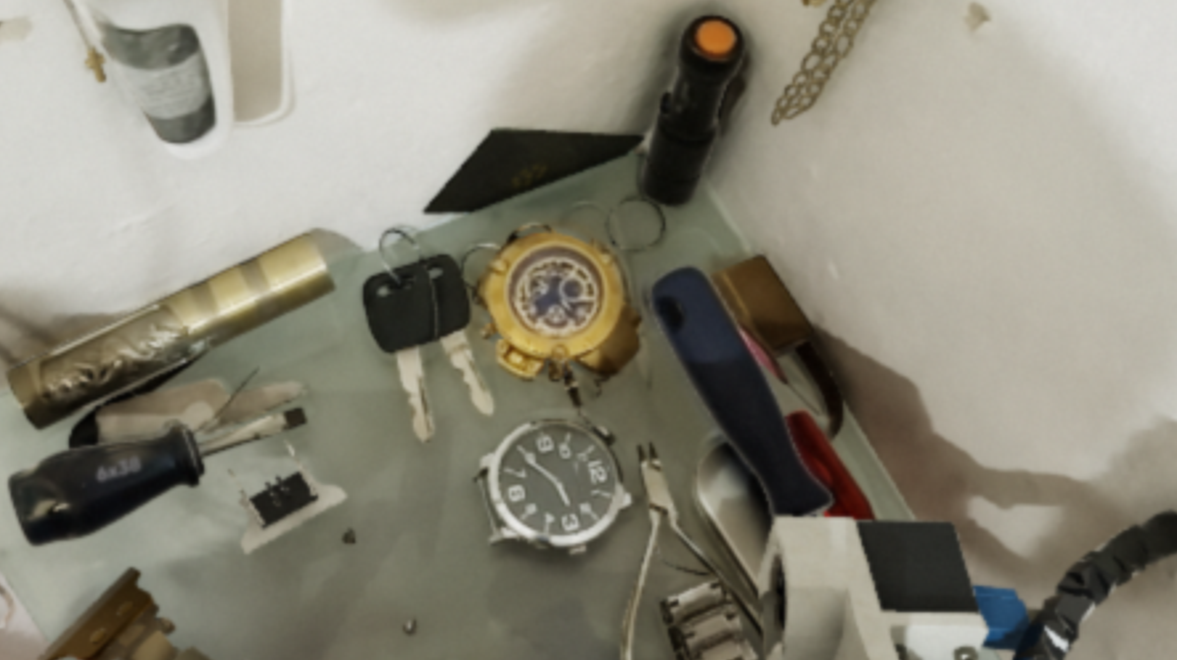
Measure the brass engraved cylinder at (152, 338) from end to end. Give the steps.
True size ≈ 10.7 cm
Endpoints: (18, 402), (322, 258)
Size in the image = √((322 − 18)² + (402 − 258)²) = 336 px
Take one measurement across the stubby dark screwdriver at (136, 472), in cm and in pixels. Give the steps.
True size ≈ 9.4 cm
Endpoints: (16, 512), (305, 416)
Size in the image = √((305 − 16)² + (512 − 416)²) = 305 px
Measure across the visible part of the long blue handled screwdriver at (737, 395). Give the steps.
True size ≈ 2.3 cm
Endpoints: (707, 413), (767, 379)
Size in the image = √((767 − 707)² + (413 − 379)²) = 69 px
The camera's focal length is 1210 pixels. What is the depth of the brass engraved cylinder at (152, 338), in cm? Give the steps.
Distance from the camera = focal length × true size ÷ size in the image = 1210 × 10.7 ÷ 336 = 38.5 cm
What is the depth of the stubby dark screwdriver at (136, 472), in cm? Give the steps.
Distance from the camera = focal length × true size ÷ size in the image = 1210 × 9.4 ÷ 305 = 37.3 cm
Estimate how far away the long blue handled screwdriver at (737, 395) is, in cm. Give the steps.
Distance from the camera = focal length × true size ÷ size in the image = 1210 × 2.3 ÷ 69 = 40.3 cm
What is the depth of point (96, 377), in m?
0.39
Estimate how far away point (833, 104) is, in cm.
36.3
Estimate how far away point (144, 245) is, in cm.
37.6
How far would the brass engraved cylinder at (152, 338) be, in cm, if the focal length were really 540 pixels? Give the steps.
Distance from the camera = focal length × true size ÷ size in the image = 540 × 10.7 ÷ 336 = 17.2 cm
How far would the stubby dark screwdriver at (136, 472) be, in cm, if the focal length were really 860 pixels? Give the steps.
Distance from the camera = focal length × true size ÷ size in the image = 860 × 9.4 ÷ 305 = 26.5 cm
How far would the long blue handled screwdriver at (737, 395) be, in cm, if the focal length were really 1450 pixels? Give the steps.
Distance from the camera = focal length × true size ÷ size in the image = 1450 × 2.3 ÷ 69 = 48.3 cm
